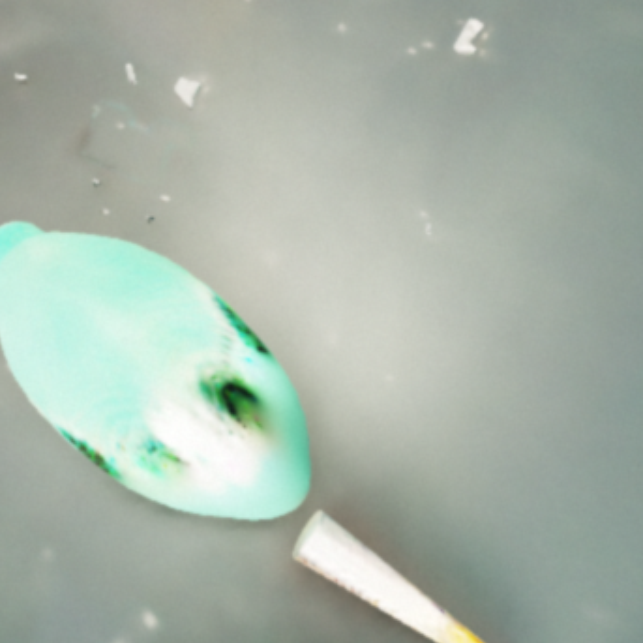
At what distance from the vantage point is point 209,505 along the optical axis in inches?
4.49

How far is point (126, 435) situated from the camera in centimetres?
10.2

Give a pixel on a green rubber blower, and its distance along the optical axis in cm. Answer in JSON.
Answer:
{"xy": [192, 435], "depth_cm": 10.3}

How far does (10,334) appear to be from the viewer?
0.105m

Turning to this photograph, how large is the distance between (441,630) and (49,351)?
0.383 ft

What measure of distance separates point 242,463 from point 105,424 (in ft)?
0.105

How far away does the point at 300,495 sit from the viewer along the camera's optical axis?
0.412 feet

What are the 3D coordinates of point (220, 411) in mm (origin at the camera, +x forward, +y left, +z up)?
(105, 25, -23)

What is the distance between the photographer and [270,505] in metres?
0.117

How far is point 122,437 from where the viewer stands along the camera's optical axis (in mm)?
103

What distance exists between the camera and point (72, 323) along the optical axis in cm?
10.0

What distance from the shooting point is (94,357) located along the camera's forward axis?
9.9cm

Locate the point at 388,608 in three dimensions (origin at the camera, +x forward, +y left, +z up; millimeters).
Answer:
(120, -15, -76)
